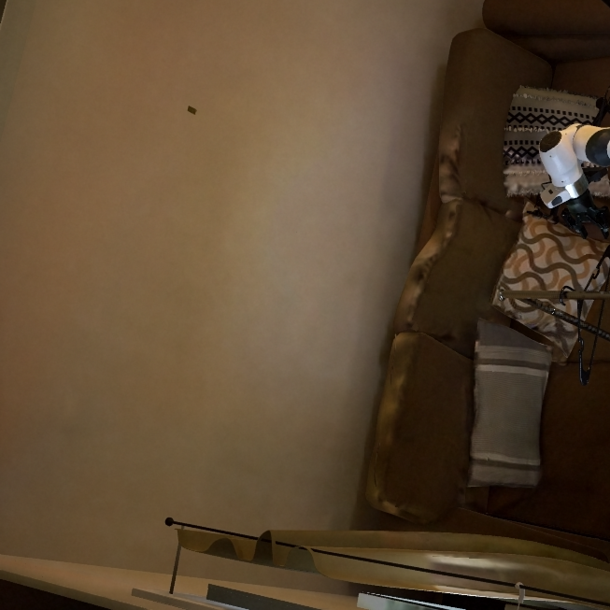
farther one between the black coat hanger located at (583, 374) and the grey striped pillow located at (517, 361) ... grey striped pillow
real length of the grey striped pillow located at (517, 361) (m) ... 0.6
